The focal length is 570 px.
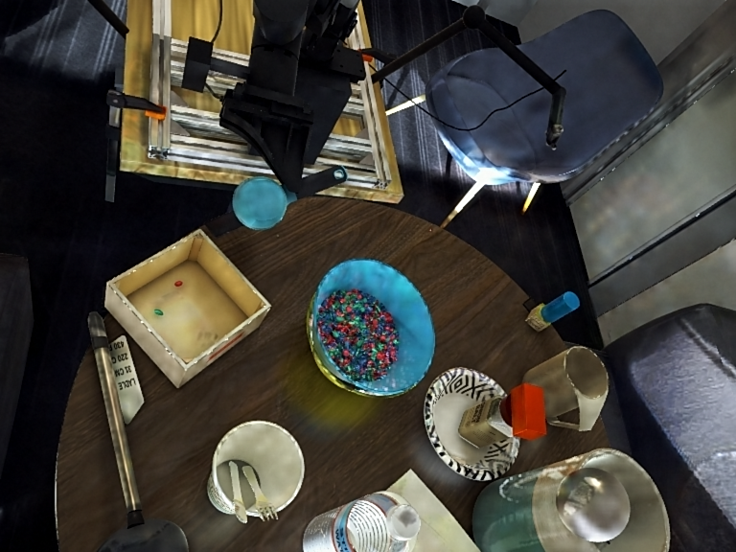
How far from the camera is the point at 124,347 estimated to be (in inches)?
26.06

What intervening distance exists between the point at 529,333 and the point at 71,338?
1299 millimetres

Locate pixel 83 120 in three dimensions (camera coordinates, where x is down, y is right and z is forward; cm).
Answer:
(-53.6, -97.9, 197.8)

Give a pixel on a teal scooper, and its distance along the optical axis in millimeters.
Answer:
(259, 192), 639 millimeters

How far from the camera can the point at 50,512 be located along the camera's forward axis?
141.1cm

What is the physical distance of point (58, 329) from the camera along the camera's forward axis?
1621mm

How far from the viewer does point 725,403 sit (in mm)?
1633

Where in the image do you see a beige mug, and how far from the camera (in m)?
(571, 376), 0.881 m

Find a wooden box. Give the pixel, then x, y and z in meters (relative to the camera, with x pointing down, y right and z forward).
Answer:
(230,310), at (0.045, -0.176, 0.737)

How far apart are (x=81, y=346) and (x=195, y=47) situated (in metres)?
1.274

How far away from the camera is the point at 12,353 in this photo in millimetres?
1285

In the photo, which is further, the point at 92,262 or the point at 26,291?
the point at 92,262

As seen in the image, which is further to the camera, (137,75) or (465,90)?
(465,90)

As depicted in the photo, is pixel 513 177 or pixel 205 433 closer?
pixel 205 433

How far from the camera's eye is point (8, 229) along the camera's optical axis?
1694 mm

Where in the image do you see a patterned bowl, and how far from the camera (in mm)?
(471,458), 782 mm

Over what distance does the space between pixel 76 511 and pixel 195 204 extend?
5.061 ft

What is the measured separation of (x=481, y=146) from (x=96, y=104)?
1.450m

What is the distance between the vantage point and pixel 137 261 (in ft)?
5.956

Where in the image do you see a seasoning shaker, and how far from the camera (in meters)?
(489, 427), 0.740 meters

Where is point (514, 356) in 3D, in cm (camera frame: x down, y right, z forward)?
(12.8, 23.1, 90.6)

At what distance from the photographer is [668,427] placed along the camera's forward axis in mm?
1716

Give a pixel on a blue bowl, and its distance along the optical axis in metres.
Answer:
(407,311), 0.774 metres
